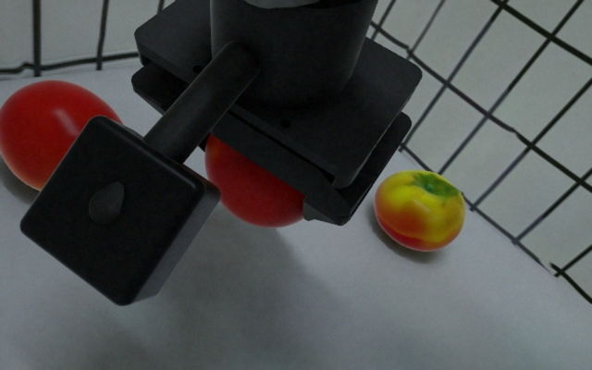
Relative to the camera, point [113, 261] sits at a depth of 11.9 centimeters.
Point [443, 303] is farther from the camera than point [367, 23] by 18.9 centimeters.
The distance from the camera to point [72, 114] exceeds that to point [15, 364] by 4.5 centimeters.
